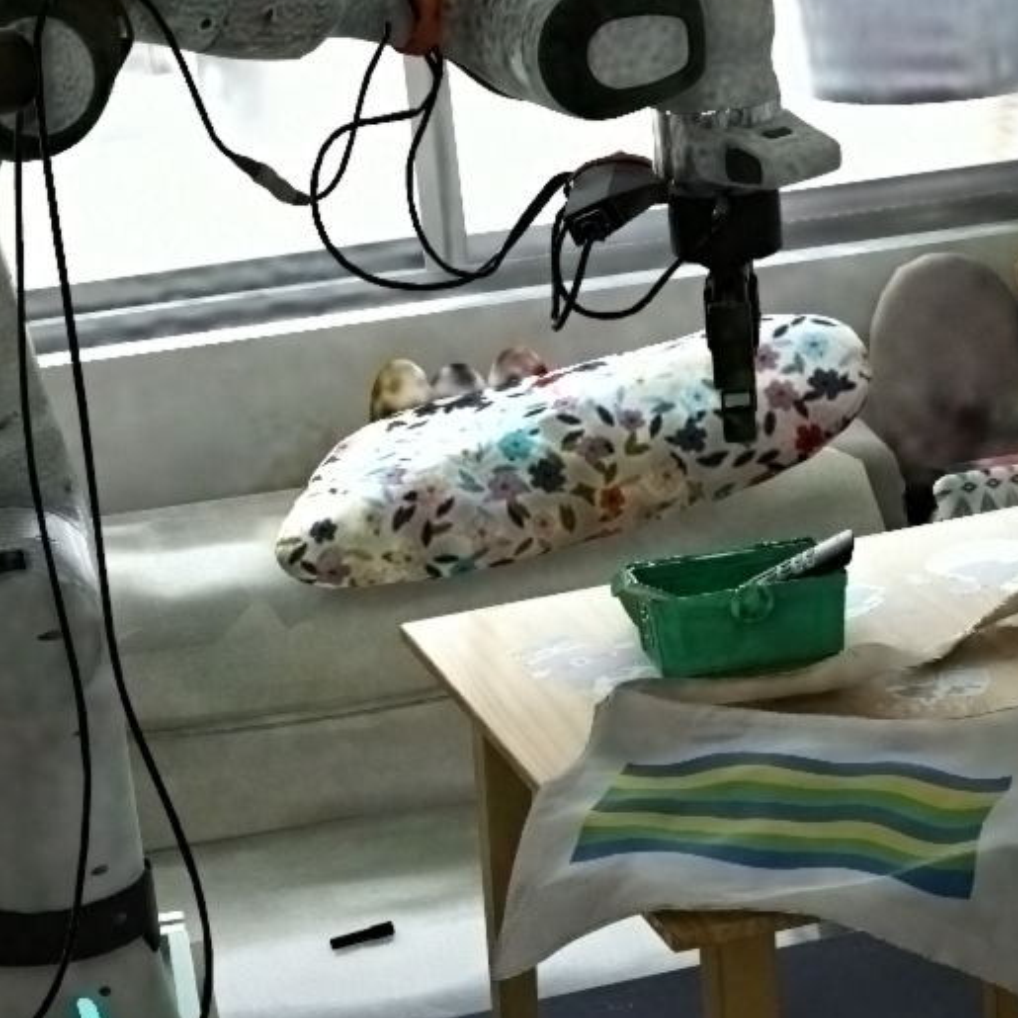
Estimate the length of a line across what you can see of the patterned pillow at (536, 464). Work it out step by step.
True size ≈ 67.7 cm
Opposite edges: (278, 533), (871, 377)
Size in the image = √((871 - 278)² + (533 - 377)²) = 613 px
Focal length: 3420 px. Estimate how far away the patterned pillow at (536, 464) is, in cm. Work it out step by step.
Distance from the camera = focal length × true size / size in the image = 3420 × 67.7 / 613 = 377.7 cm
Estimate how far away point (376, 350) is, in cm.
403.5
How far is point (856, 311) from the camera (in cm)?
411.5
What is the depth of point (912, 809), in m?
2.092
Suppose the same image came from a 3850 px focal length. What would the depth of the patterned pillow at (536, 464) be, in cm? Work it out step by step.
Distance from the camera = focal length × true size / size in the image = 3850 × 67.7 / 613 = 425.2 cm
